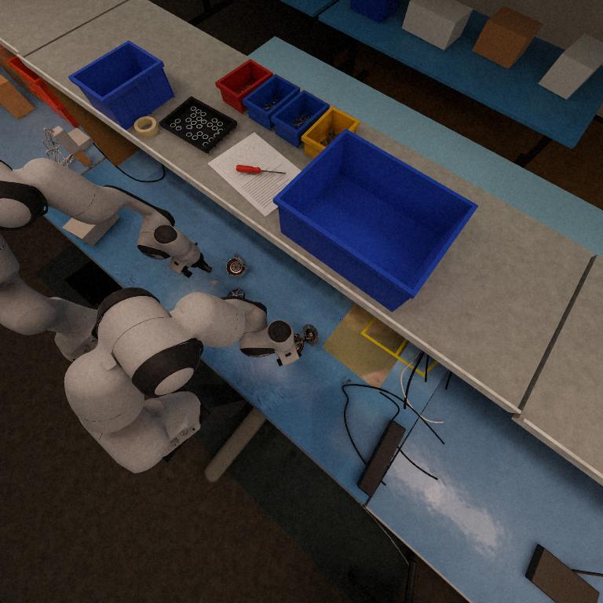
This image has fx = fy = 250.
how far away is the bin near (305, 102) from the camera in this shot
I need it in cm. Return JSON.
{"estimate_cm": 92.2}
how far away is the spot at pixel (454, 322) from the camera in this shot
I need it in cm. Return JSON.
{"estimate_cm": 70.4}
how far away is the paper sheet near (245, 150) from the camera in this shot
I need it in cm. Return JSON.
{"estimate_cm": 88.6}
how far away is the blue crate near (377, 211) from the camera in this shot
I need it in cm. Return JSON.
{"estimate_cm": 80.9}
how far away is the spot at pixel (218, 163) from the camera in this shot
I need it in cm. Return JSON.
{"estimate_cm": 86.6}
how far away is the tray near (186, 111) from the camera in this shot
I need it in cm. Return JSON.
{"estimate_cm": 94.0}
Measure the straight-line distance from the blue crate near (377, 211) to the paper sheet near (245, 150). I need it in cm. Return JSON.
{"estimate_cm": 50.5}
Tell me how far into the scene the power strip near (382, 459) sits, measured from the camera. I need it in cm. Return JSON.
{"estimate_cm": 97.9}
